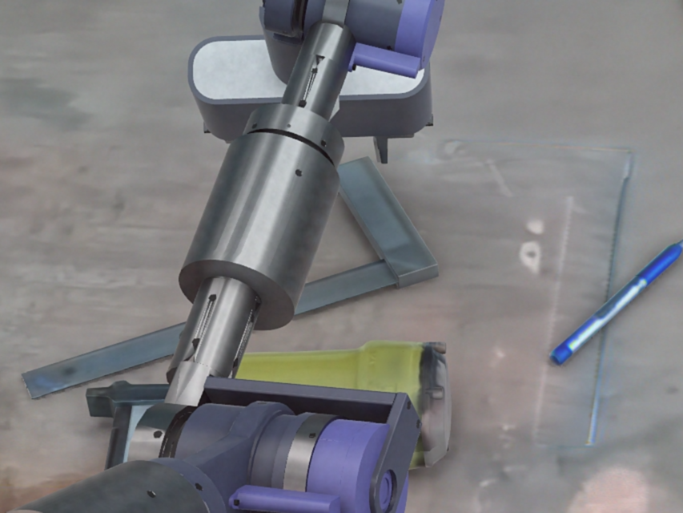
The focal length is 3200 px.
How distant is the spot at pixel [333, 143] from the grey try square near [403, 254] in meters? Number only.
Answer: 0.37
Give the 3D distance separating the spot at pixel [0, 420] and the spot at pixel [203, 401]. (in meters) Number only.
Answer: 0.40
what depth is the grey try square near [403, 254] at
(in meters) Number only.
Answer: 2.27
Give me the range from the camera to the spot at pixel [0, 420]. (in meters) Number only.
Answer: 2.19
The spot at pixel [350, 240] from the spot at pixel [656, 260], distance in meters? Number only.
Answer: 0.22
